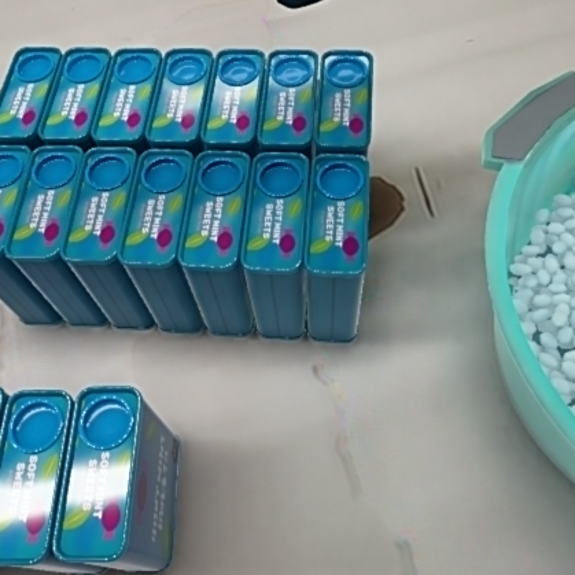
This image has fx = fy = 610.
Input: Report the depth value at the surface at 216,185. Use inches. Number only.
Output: 15.0
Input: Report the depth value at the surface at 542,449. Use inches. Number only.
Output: 15.0
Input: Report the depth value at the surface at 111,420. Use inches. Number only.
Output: 12.4
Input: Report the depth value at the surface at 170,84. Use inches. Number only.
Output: 16.5
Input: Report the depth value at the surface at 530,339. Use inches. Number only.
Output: 14.4
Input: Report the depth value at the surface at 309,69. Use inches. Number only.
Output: 16.4
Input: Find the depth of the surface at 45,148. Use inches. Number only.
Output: 15.5
